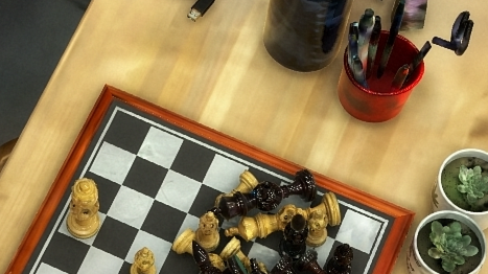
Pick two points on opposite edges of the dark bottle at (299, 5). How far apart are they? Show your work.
True size ≈ 9.0 cm
Edges: (269, 0), (348, 15)
Size in pixels = √((348 - 269)² + (15 - 0)²) = 80 px
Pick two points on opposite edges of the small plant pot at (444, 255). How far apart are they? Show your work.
True size ≈ 7.8 cm
Edges: (412, 237), (479, 270)
Size in pixels = √((479 - 412)² + (270 - 237)²) = 75 px
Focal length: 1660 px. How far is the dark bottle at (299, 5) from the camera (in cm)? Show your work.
Depth = focal length · true size / size in pixels = 1660 · 9.0 / 80 = 186.8 cm
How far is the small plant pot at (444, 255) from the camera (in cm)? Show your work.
Depth = focal length · true size / size in pixels = 1660 · 7.8 / 75 = 172.6 cm
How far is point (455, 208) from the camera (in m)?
1.80
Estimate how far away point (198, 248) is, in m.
1.74
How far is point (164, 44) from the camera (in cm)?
193.4
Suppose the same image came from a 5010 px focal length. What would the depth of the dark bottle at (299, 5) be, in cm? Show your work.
Depth = focal length · true size / size in pixels = 5010 · 9.0 / 80 = 563.6 cm
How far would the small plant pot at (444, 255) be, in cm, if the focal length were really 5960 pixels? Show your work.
Depth = focal length · true size / size in pixels = 5960 · 7.8 / 75 = 619.8 cm
